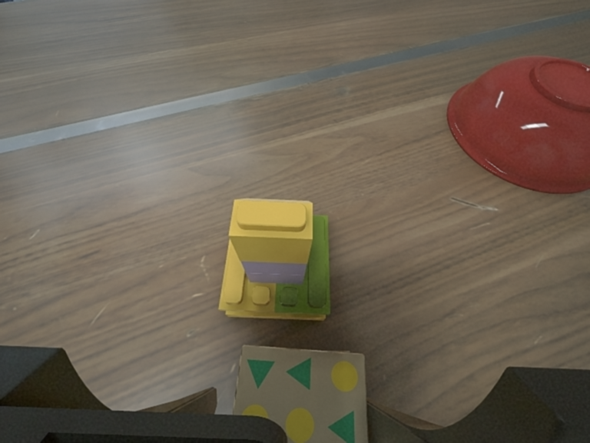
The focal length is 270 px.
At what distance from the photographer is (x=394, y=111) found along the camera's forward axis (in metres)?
0.280

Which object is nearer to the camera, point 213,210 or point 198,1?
point 213,210

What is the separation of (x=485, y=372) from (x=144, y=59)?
0.426 metres

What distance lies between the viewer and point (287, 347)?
0.574ft

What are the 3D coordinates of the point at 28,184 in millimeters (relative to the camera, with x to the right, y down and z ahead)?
(-222, -31, 226)

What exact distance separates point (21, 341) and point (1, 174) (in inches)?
5.91

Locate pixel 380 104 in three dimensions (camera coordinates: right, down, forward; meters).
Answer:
(0.090, -0.122, 0.284)

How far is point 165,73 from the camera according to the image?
29.7cm

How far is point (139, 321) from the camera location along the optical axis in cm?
18.0

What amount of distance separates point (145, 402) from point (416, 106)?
337 mm

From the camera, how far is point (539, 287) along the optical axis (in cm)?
19.8

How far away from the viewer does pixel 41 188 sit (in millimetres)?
224

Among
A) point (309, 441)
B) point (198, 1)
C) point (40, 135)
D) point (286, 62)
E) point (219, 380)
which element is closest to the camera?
point (309, 441)

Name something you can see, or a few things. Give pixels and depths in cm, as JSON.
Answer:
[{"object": "red bowl", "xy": [549, 125], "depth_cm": 21.5}]

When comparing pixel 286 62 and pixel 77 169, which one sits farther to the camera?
pixel 286 62

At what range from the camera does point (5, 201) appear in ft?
0.715

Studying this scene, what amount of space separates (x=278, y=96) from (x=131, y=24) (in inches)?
8.84

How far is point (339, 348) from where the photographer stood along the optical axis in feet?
0.575
